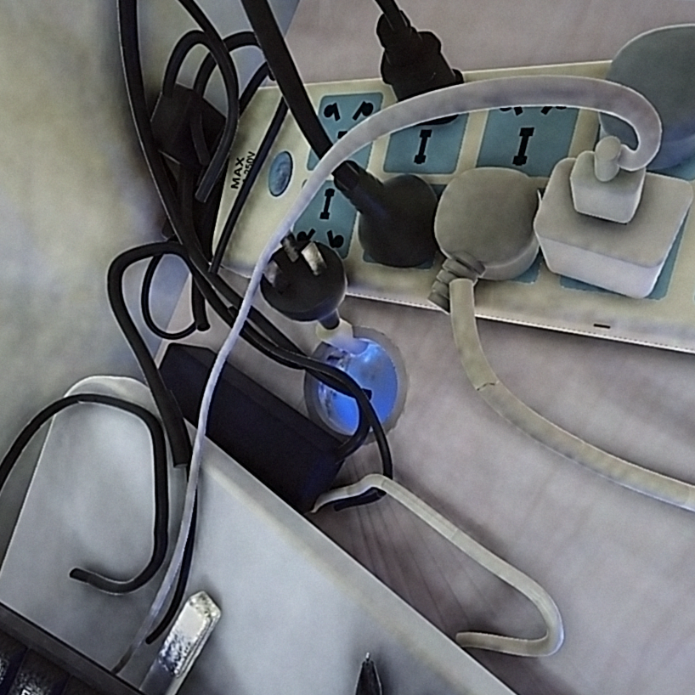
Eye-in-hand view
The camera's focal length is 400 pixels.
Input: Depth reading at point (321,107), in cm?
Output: 20.3cm
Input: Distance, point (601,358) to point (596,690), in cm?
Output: 13.8cm
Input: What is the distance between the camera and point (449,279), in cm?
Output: 13.2cm
